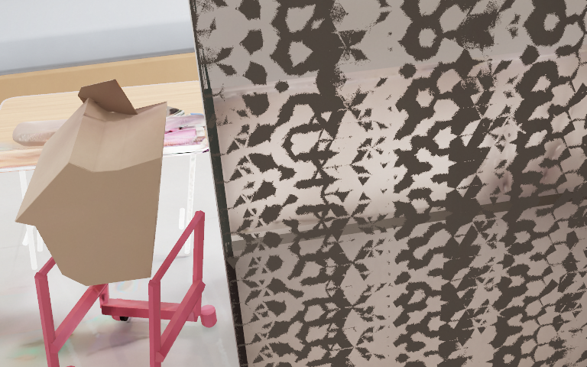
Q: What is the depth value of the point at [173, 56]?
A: 3.50 metres, roughly.
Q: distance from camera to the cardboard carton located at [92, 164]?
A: The depth is 1.75 metres.
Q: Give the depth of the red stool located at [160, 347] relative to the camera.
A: I'd say 2.00 metres.
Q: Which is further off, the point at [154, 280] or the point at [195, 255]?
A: The point at [195, 255], by depth.
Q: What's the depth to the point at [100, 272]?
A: I'd estimate 1.87 metres.
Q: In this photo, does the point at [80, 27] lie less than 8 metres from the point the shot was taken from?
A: Yes.
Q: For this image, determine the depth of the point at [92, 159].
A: Roughly 1.76 metres.
